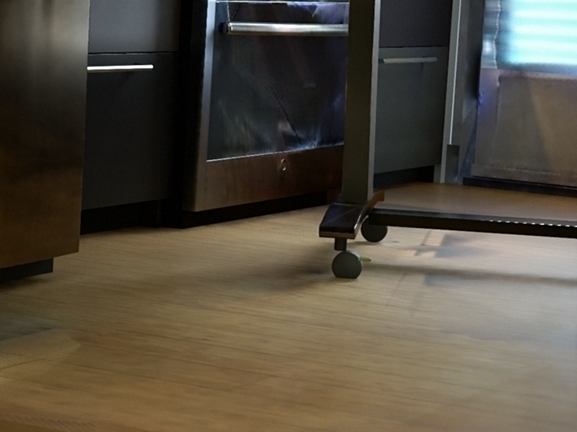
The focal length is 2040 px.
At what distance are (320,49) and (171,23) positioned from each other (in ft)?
1.964

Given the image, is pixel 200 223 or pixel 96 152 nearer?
pixel 96 152

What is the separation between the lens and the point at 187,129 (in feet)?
14.417

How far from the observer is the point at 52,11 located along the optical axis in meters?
3.518

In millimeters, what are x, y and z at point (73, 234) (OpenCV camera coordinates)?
(-387, 33, 3670)

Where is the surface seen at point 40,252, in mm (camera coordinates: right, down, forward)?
(-433, 63, 3563)

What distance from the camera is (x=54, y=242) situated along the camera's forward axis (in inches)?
141.91

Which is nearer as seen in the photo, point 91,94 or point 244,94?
point 91,94

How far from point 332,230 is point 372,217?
0.281 meters

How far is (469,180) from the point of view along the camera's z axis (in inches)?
223.37

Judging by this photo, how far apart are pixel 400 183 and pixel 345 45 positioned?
77.0 cm

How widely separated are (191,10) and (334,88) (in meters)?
0.653

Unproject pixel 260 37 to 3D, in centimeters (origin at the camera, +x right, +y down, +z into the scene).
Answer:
(-6.3, -40.0, 457.1)

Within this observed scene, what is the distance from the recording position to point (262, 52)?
4.588 metres

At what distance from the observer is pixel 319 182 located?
4.910m

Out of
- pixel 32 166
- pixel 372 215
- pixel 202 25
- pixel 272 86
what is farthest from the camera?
pixel 272 86

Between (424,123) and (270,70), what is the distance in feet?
3.392

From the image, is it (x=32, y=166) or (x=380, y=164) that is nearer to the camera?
(x=32, y=166)

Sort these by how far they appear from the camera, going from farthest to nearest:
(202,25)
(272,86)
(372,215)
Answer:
1. (272,86)
2. (202,25)
3. (372,215)

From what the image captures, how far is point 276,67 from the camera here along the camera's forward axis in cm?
465.5

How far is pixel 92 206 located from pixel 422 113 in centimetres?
162.3

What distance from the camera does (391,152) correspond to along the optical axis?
5.406 m

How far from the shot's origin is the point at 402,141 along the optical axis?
5.458 metres
